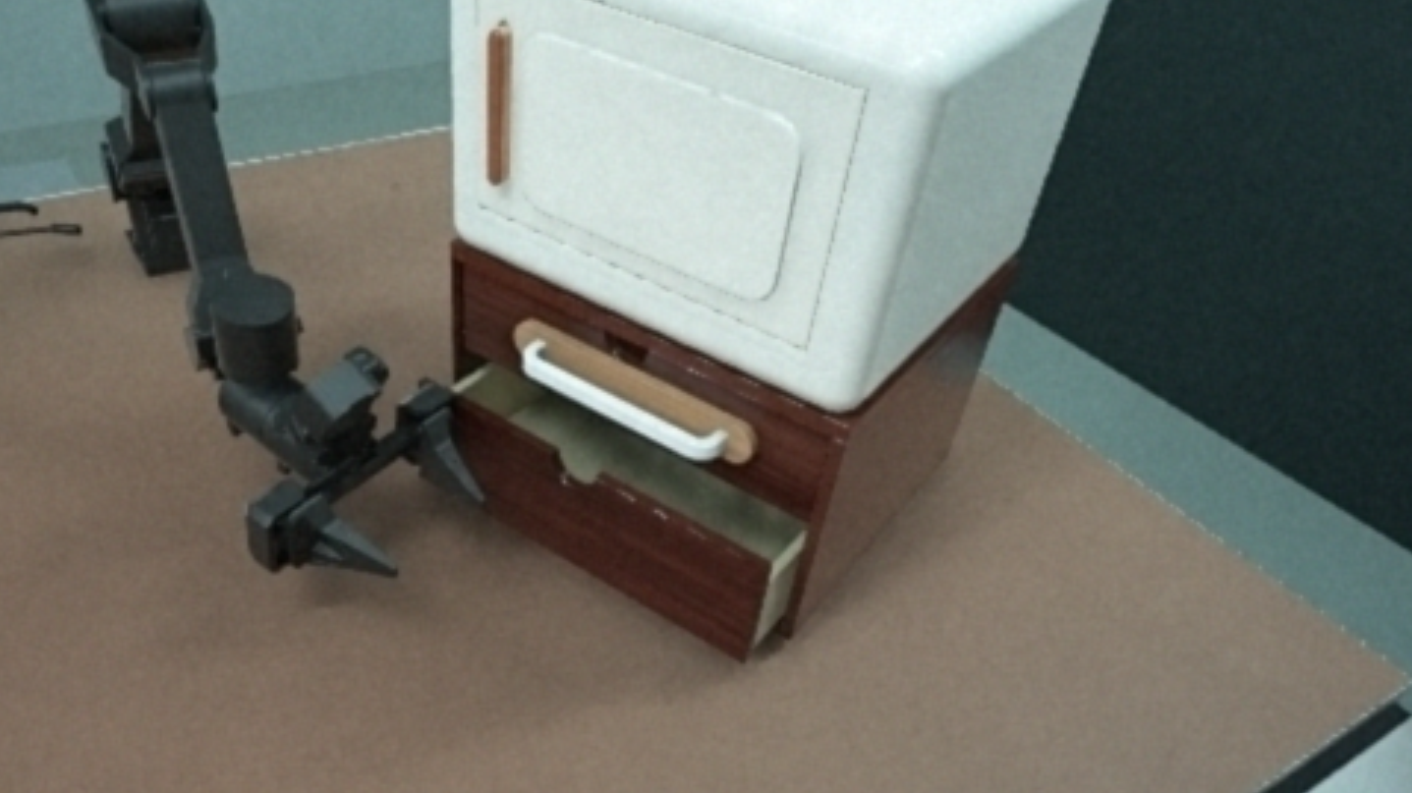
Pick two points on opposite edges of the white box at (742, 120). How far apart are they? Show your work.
Physical span ~ 42.5 cm
Endpoints: (451, 49), (1040, 194)
Apparent span = sqrt((1040 - 451)**2 + (194 - 49)**2) = 607 px
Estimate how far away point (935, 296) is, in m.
0.737
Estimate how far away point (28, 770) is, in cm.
71.8
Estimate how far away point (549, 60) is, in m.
0.693
